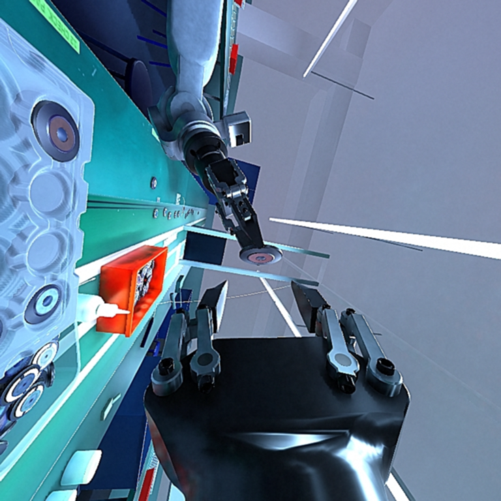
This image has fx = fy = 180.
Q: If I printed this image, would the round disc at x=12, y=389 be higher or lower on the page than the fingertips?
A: lower
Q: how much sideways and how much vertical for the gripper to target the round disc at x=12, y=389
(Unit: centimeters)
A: 33.9 cm left, 17.3 cm down
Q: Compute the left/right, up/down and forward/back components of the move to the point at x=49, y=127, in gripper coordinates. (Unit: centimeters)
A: 18.7 cm left, 14.1 cm up, 1.5 cm forward
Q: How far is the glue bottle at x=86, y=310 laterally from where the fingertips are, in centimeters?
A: 32.4 cm left
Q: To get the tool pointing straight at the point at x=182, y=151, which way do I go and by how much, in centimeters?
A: 11.9 cm left, 15.9 cm up
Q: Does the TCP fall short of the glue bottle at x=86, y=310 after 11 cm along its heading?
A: yes
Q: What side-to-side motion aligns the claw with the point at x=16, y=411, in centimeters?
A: 36.9 cm left
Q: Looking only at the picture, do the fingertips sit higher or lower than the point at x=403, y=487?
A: higher
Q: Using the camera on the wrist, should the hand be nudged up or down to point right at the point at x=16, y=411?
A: down
